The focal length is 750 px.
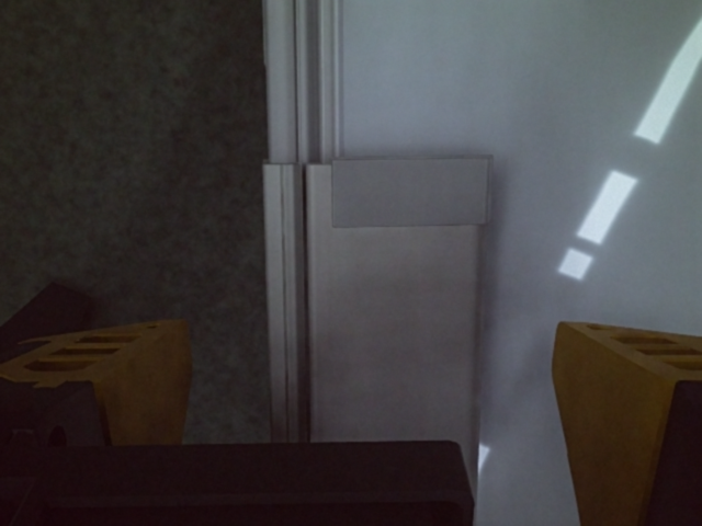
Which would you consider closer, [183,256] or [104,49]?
[104,49]

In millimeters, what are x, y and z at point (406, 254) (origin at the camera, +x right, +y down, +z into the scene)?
(13, -2, 169)

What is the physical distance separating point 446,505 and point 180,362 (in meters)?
0.086

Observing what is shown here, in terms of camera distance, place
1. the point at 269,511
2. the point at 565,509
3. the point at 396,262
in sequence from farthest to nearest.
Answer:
1. the point at 565,509
2. the point at 396,262
3. the point at 269,511

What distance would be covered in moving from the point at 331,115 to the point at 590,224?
0.223 feet

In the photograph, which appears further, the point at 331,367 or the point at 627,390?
the point at 331,367

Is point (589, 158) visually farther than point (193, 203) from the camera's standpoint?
No

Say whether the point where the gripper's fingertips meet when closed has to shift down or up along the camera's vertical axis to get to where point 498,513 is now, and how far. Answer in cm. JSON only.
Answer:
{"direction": "down", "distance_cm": 4.6}

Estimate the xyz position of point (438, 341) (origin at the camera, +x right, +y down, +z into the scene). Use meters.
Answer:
(0.020, 0.018, 0.175)

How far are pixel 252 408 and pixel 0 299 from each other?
28.7 centimetres

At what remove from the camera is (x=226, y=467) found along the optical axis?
0.083 meters

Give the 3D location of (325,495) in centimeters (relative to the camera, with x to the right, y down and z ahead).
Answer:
(-0.3, 2.5, 7.9)

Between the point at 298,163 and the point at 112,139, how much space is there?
2.077ft

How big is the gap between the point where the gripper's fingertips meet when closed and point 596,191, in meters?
0.066

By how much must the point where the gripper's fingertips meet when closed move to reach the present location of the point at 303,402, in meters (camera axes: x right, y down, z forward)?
(-0.016, 0.013, 0.005)

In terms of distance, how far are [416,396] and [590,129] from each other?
0.075m

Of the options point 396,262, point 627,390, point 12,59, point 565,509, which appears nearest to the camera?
point 627,390

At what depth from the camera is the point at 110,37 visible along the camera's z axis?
2.382 ft

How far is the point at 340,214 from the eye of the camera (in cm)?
16.5

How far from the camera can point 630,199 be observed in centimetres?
18.0

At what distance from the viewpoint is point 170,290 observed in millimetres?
788

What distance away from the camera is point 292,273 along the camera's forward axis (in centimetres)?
16.9

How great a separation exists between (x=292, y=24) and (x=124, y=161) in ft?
2.075

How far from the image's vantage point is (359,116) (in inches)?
6.67

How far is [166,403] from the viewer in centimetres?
14.6

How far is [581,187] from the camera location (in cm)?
17.8

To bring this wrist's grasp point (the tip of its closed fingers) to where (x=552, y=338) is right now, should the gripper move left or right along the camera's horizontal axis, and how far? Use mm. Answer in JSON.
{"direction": "right", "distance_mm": 45}
